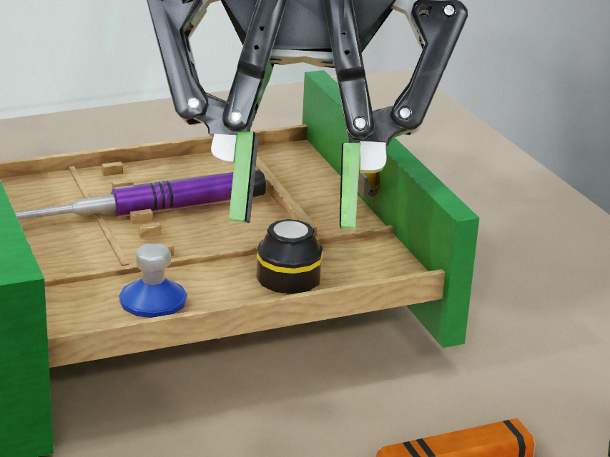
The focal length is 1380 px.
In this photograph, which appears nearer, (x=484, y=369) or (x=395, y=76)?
(x=484, y=369)

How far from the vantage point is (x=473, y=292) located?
2.279ft

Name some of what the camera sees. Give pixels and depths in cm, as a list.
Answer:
- short black cylinder (296, 256): 59.2 cm
- purple screwdriver (156, 193): 65.4 cm
- blue cone (153, 294): 57.9 cm

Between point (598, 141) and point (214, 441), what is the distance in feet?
5.928

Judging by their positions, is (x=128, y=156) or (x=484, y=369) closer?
(x=484, y=369)

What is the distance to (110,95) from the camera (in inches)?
80.69

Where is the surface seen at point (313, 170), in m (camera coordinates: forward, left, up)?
(0.709, -0.004, 0.030)

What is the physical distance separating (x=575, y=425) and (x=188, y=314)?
175 mm

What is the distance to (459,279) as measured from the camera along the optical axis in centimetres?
60.4

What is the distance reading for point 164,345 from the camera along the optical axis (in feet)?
1.863

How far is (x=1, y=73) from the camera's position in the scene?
77.29 inches

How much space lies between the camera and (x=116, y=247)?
24.61 inches

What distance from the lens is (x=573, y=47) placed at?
2.178 meters

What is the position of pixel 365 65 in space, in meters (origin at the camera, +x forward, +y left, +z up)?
(2.041, -0.089, 0.242)

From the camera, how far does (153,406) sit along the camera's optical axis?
0.597m

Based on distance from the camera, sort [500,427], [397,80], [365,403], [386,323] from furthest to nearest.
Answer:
[397,80], [386,323], [365,403], [500,427]

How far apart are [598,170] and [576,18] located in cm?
29.1

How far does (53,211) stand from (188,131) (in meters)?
0.221
